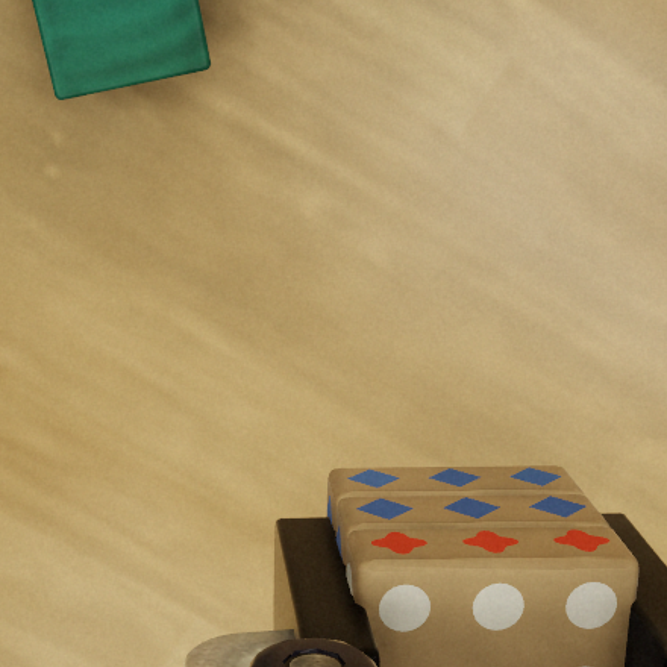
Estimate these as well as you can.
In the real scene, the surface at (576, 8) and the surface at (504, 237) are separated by 4 cm, point to point.
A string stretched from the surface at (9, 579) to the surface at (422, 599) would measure 15 cm.
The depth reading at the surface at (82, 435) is 26 cm.
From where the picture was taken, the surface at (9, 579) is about 27 cm away.
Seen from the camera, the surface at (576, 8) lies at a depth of 25 cm.
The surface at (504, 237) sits 26 cm from the camera.
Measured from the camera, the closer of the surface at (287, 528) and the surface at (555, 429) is the surface at (287, 528).
